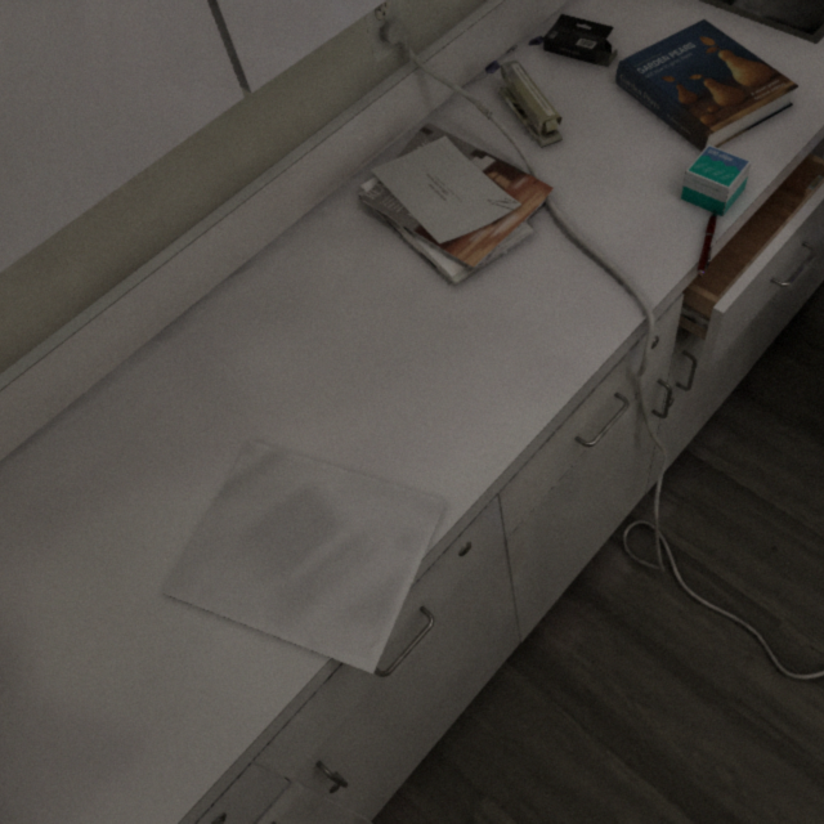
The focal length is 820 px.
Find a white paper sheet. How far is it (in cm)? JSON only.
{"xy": [305, 567], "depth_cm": 104.6}
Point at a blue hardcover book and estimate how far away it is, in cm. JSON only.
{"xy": [686, 86], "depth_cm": 139.5}
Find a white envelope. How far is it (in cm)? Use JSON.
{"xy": [448, 180], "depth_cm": 135.5}
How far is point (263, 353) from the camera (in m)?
1.239
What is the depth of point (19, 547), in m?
1.105
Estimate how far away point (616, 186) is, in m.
1.349
